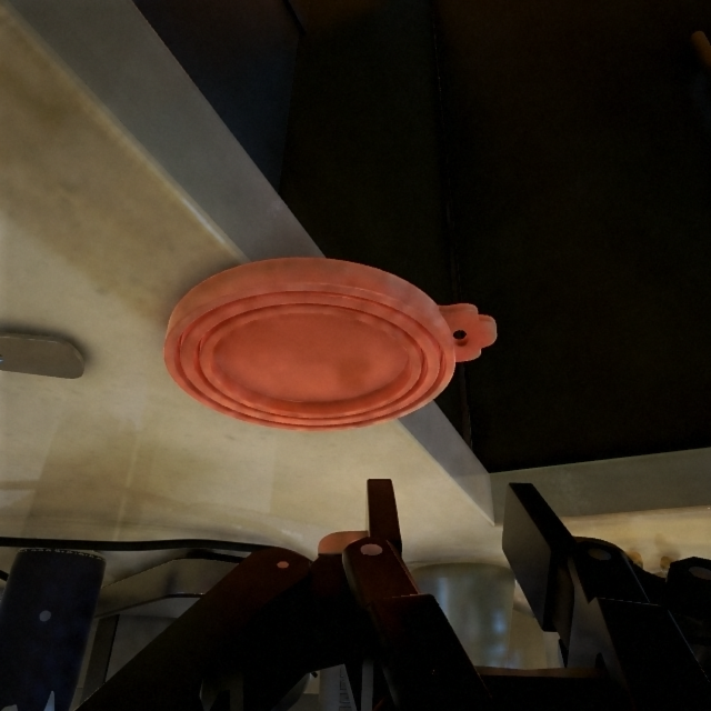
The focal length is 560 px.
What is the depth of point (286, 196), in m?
0.236
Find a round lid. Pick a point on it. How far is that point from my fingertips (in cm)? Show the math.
Where the fingertips would meet: pixel (446, 511), depth ≈ 16.4 cm
Round lid: pixel (321, 324), depth ≈ 17.1 cm
Forward = object depth − fingertip depth = 17.1 − 16.4 = 0.7 cm
Right of the fingertips ≈ -3.7 cm
Down from the fingertips ≈ -5.5 cm
Total distance = √(forward² + right² + down²) = √(0.7² + (-3.7)² + (-5.5)²) = 6.7 cm
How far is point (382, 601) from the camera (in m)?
0.094
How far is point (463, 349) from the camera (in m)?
0.185
